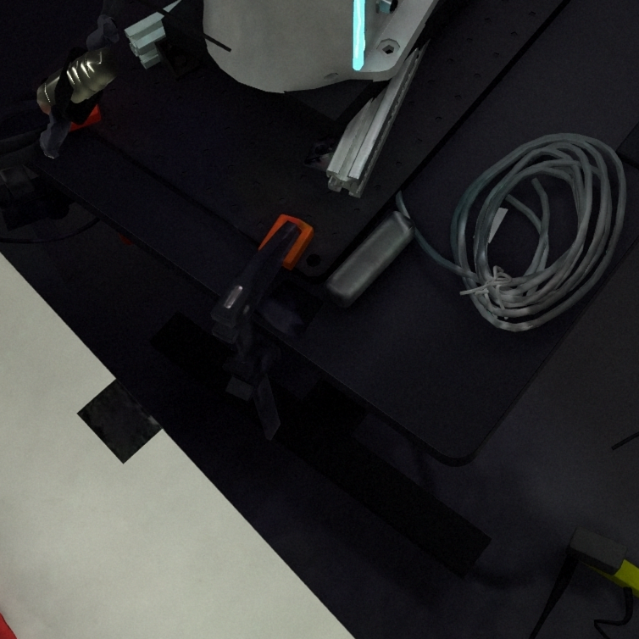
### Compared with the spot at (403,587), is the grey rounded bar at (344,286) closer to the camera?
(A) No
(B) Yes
B

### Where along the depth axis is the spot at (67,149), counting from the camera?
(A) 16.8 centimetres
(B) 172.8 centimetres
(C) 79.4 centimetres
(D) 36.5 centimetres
C

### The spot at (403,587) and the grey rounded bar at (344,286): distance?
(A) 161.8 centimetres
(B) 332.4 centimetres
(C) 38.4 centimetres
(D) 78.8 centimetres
D

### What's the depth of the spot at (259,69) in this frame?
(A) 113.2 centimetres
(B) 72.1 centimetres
B

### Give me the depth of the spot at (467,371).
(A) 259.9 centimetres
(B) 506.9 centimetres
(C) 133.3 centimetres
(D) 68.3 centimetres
D

